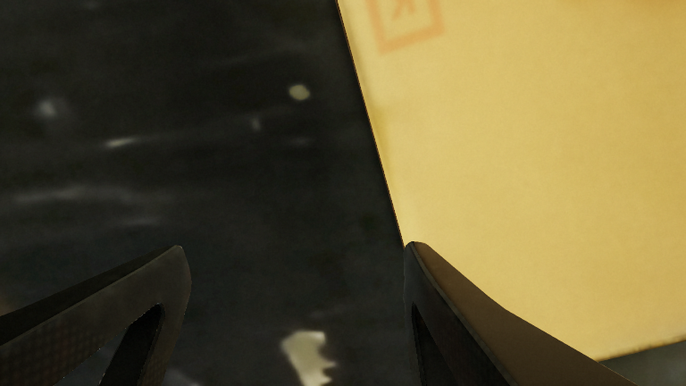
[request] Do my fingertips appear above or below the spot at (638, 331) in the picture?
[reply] In the picture, the fingertips are above the spot at (638, 331).
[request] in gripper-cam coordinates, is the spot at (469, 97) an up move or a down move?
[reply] The answer is up.
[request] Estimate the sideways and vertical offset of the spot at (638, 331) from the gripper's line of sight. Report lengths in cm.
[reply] About 15.3 cm to the right and 8.0 cm down.
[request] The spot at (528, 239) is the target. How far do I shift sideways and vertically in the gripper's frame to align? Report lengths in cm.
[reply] The sideways and vertical offset from the gripper's axis to the spot at (528, 239) is 9.9 cm to the right and 4.0 cm down.
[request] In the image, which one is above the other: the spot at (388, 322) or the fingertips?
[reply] In the image, the fingertips are above the spot at (388, 322).
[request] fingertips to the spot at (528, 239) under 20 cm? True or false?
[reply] True
